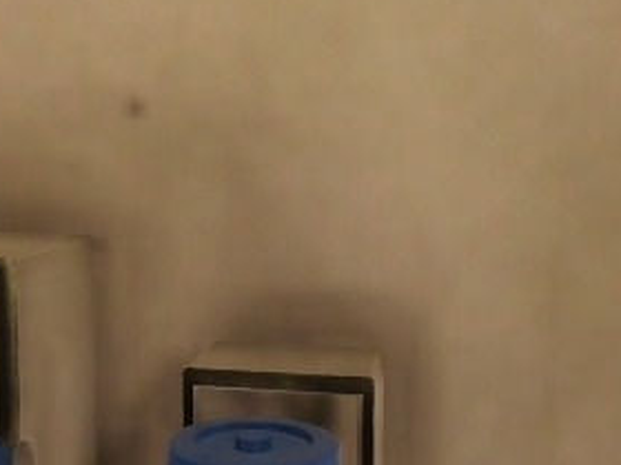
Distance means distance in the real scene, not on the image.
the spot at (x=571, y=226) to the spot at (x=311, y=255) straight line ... 2.6cm
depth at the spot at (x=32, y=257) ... 9.1cm
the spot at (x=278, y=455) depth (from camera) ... 8.0cm
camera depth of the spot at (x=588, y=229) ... 10.0cm
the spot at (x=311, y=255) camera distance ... 10.4cm
